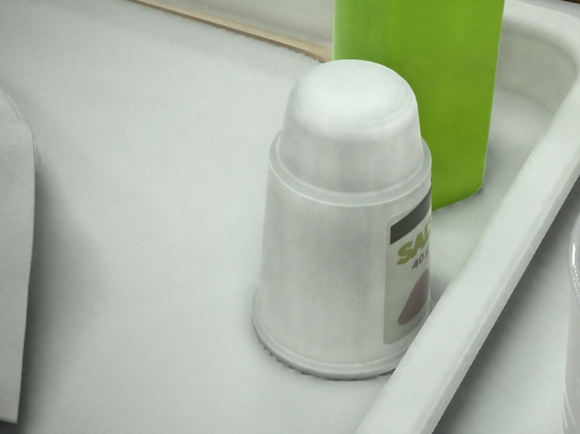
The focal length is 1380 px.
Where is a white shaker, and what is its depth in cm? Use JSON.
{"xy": [339, 317], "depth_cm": 32.2}
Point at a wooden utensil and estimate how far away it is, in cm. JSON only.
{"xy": [319, 54], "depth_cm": 44.0}
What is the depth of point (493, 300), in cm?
31.9
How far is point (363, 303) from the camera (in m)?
0.320
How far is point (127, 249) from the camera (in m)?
0.366
